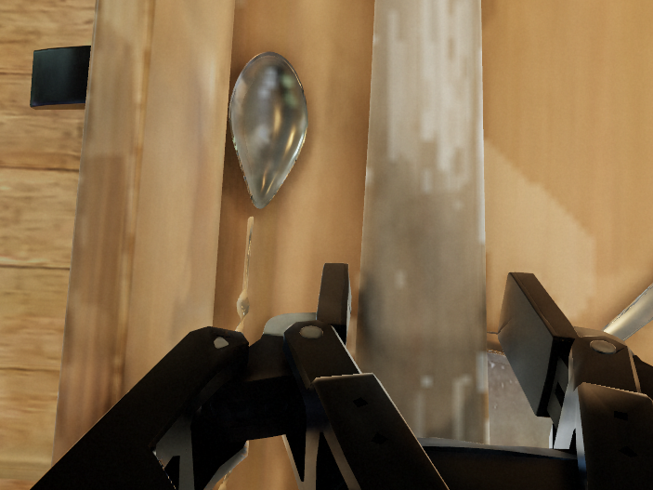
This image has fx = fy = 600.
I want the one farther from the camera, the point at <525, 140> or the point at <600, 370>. point at <525, 140>
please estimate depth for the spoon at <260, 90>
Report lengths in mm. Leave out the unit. 200
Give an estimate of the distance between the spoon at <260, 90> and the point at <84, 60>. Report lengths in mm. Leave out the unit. 563
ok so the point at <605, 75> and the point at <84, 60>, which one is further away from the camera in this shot point at <84, 60>
